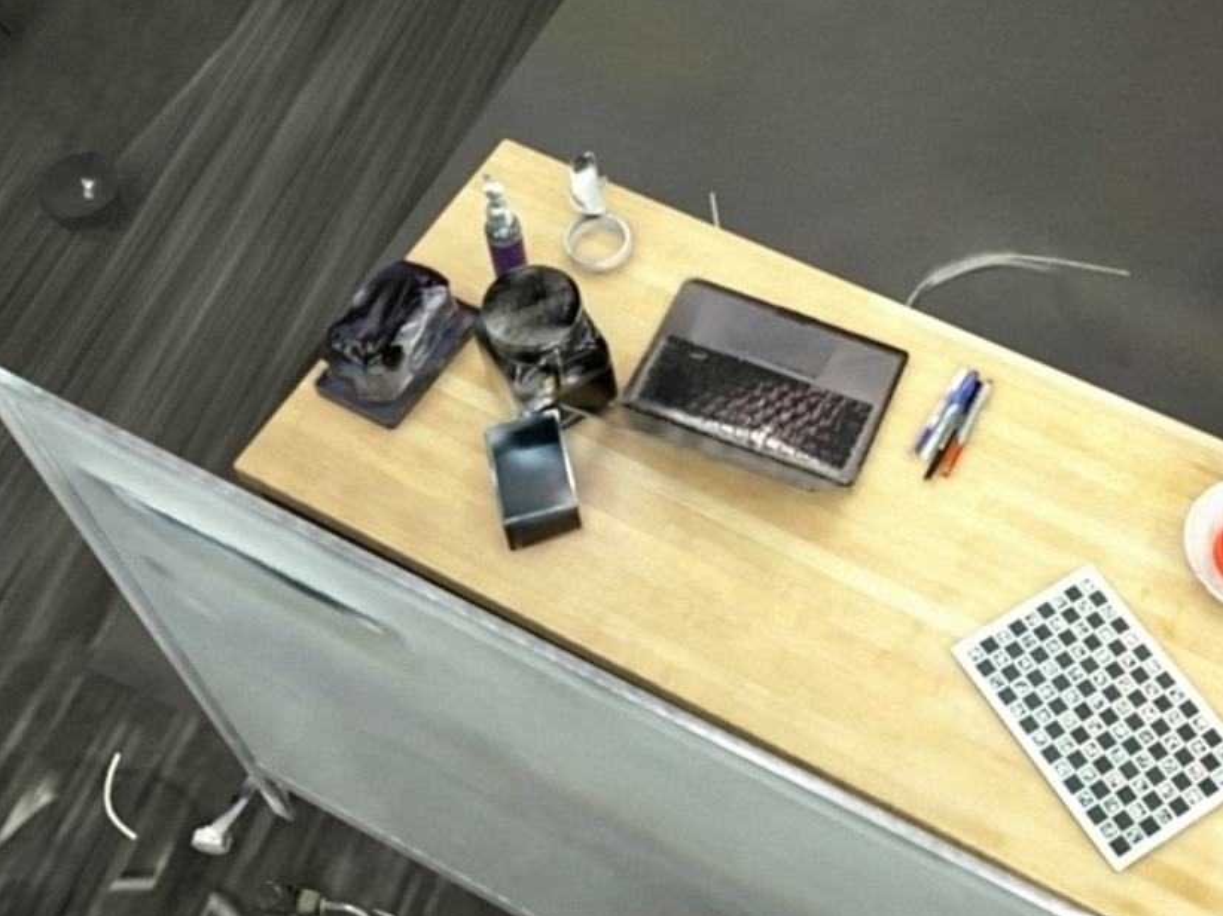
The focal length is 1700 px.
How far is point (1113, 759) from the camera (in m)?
1.841
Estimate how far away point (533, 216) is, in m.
2.295
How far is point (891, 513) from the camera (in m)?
2.025
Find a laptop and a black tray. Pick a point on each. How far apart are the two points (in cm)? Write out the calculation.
Laptop: pixel (826, 405), depth ~ 209.5 cm
Black tray: pixel (512, 445), depth ~ 206.7 cm
Offset in the image plane ~ 38.6 cm
Depth offset = 209.5 - 206.7 = 2.8 cm
Distance = sqrt(offset in the image plane**2 + depth offset**2) = sqrt(38.6**2 + 2.8**2) = 38.7 cm
